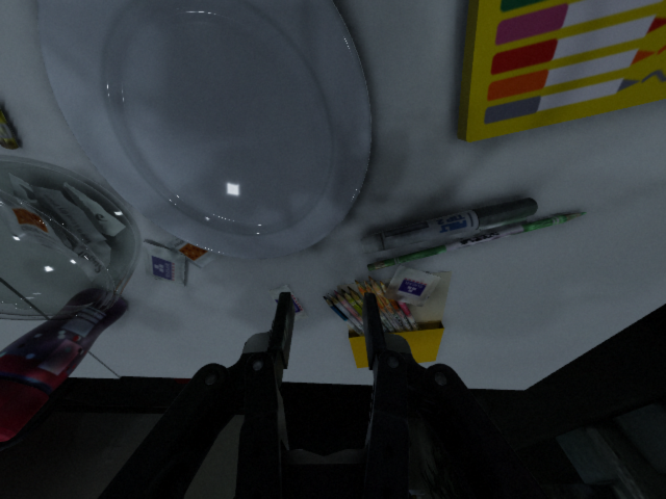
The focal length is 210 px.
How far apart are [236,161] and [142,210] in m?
0.087

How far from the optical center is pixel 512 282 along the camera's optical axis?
0.231 m

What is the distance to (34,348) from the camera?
17.7 centimetres

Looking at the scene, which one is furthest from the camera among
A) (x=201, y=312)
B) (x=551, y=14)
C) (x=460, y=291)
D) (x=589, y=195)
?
(x=201, y=312)

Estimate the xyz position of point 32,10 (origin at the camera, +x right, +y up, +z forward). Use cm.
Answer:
(-15.6, 12.4, 10.9)

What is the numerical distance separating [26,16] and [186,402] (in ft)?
0.692

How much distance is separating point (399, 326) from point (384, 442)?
0.217m

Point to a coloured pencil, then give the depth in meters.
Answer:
(377, 290), 0.225 meters

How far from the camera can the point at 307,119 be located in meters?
0.136

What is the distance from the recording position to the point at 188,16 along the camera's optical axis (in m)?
0.108

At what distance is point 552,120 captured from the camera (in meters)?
0.123

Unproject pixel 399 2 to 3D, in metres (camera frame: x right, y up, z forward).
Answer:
(0.034, 0.127, 0.107)

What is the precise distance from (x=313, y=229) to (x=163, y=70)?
13.2 cm

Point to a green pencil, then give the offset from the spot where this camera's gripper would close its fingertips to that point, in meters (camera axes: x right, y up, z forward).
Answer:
(495,235), offset (0.147, 0.045, 0.050)

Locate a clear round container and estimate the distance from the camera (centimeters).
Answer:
(105,226), 14.0 centimeters

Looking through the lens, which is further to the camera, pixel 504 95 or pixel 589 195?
pixel 589 195

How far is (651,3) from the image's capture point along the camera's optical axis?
0.095 metres

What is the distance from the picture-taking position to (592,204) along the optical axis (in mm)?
175

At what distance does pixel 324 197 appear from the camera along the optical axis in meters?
0.162
